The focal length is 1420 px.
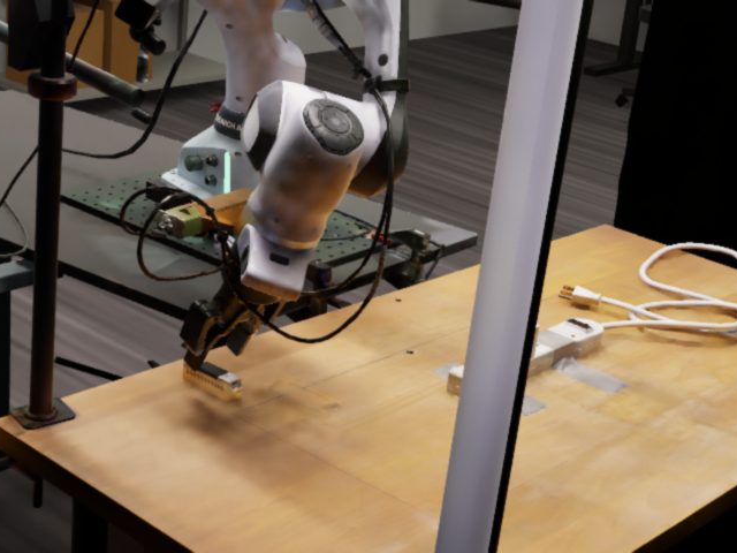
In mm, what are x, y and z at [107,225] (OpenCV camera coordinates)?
(-381, -75, 2085)

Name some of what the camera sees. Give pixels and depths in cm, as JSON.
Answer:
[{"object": "white power strip", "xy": [586, 336], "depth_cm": 184.0}]

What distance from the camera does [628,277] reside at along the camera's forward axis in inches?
84.57

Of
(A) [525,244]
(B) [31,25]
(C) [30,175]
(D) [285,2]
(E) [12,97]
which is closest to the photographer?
(A) [525,244]

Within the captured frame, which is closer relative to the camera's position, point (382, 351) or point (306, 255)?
point (306, 255)

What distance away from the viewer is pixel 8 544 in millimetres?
2658

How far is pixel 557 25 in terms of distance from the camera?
88.7 cm

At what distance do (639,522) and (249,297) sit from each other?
47.5 cm

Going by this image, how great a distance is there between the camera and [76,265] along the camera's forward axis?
6.315 ft

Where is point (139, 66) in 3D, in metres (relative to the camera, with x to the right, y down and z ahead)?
(-0.234, -0.215, 1.458)

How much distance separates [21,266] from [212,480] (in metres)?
0.650

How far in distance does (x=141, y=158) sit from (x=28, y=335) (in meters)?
1.258

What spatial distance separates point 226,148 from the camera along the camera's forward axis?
6.586 ft

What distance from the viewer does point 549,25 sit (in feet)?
2.911

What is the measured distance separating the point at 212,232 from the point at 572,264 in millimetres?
552

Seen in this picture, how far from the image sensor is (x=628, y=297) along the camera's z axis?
206.6 centimetres

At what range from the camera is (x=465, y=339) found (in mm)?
1862

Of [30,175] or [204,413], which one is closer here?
[204,413]
